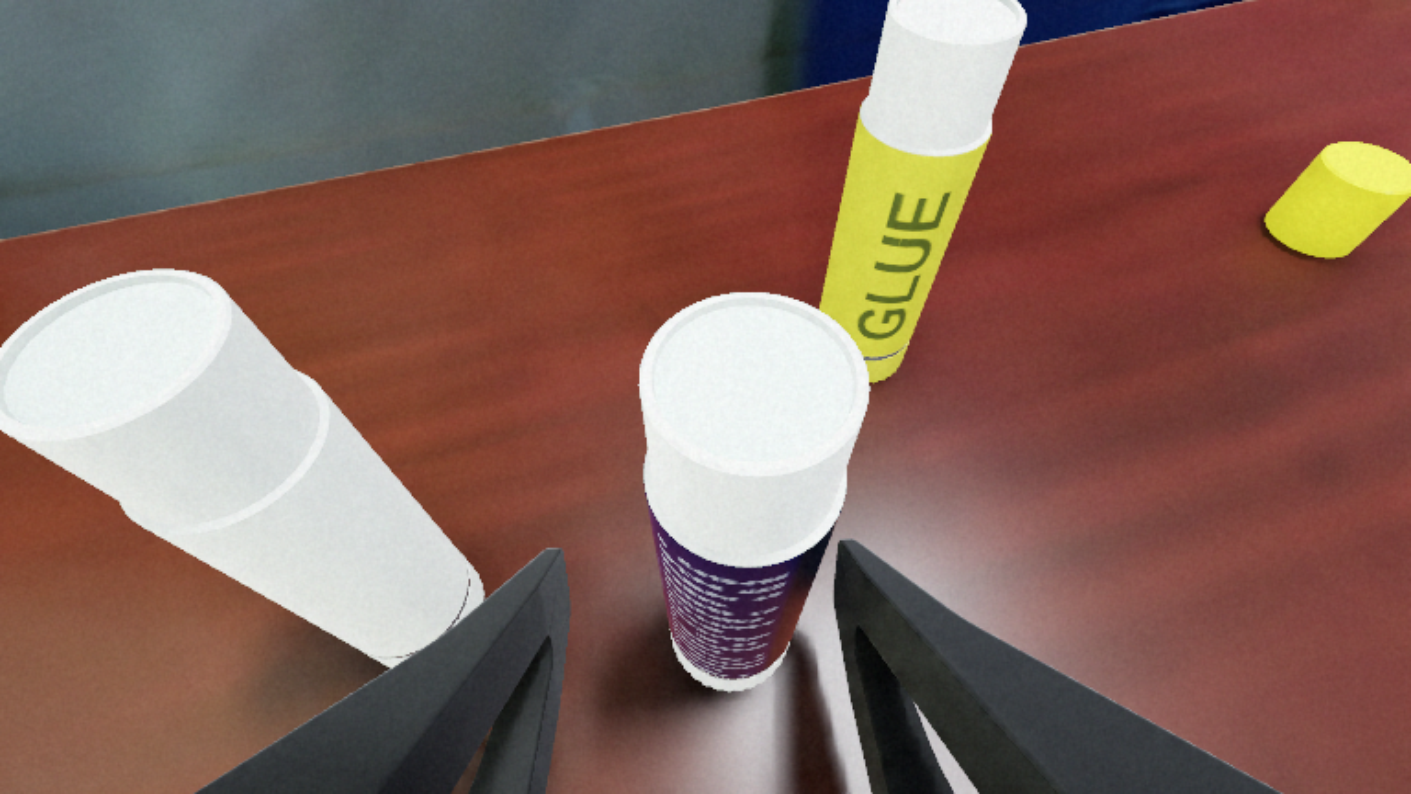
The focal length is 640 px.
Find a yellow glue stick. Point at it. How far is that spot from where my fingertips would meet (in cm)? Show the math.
Where the fingertips would meet: at (701, 571), depth ≈ 11.4 cm
Yellow glue stick: at (952, 74), depth ≈ 10.3 cm
Ahead = object depth - fingertip depth = 10.3 - 11.4 = -1.1 cm
Right of the fingertips ≈ 4.1 cm
Down from the fingertips ≈ -8.3 cm
Distance = sqrt(ahead^2 + right^2 + down^2) = sqrt((-1.1)^2 + 4.1^2 + (-8.3)^2) = 9.3 cm
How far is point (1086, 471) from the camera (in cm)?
15.5
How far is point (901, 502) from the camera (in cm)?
15.1
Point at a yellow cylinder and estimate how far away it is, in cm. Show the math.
Pixel: (1338, 182)
Edges: (1308, 165), (1374, 231)
Size in pixels = sqrt((1374 - 1308)^2 + (231 - 165)^2) = 93 px
True size ≈ 2.7 cm
Depth = focal length * true size / size in pixels = 640 * 2.7 / 93 = 18.6 cm
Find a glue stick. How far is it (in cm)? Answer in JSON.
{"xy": [790, 374], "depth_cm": 6.3}
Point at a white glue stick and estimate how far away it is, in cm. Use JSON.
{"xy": [74, 379], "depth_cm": 6.3}
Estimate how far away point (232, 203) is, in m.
0.217
